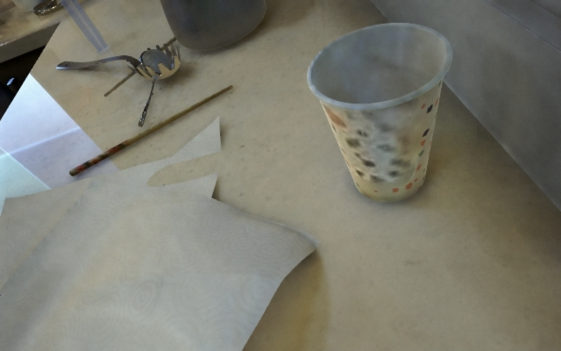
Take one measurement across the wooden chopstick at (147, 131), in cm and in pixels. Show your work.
Real size ≈ 22.6 cm
Edges: (69, 174), (232, 85)
Size in the image = √((232 − 69)² + (174 − 85)²) = 186 px
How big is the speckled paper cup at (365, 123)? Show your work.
Real size ≈ 11.7 cm
Edges: (353, 180), (389, 22)
Size in the image = √((389 − 353)² + (180 − 22)²) = 162 px
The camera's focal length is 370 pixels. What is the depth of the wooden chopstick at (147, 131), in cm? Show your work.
Distance from the camera = focal length × real size ÷ size in the image = 370 × 22.6 ÷ 186 = 45.0 cm
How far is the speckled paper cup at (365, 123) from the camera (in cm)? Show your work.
Distance from the camera = focal length × real size ÷ size in the image = 370 × 11.7 ÷ 162 = 26.7 cm
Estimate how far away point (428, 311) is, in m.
0.233
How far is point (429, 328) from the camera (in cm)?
22.6
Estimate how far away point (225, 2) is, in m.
0.507
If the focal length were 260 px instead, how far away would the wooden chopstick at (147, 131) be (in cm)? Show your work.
Distance from the camera = focal length × real size ÷ size in the image = 260 × 22.6 ÷ 186 = 31.6 cm
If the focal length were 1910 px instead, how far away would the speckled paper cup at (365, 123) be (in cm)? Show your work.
Distance from the camera = focal length × real size ÷ size in the image = 1910 × 11.7 ÷ 162 = 137.9 cm
